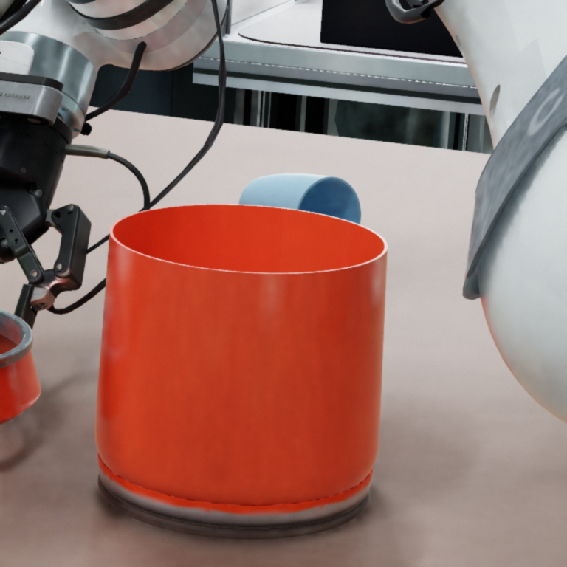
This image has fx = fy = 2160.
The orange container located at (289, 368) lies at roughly 1.3 m from the camera.
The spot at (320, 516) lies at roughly 1.3 m from the camera.
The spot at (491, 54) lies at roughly 0.7 m from the camera.
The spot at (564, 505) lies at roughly 1.4 m from the camera.
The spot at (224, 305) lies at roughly 1.3 m from the camera.
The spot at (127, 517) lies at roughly 1.4 m from the camera.
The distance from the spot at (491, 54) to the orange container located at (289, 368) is 0.6 m.
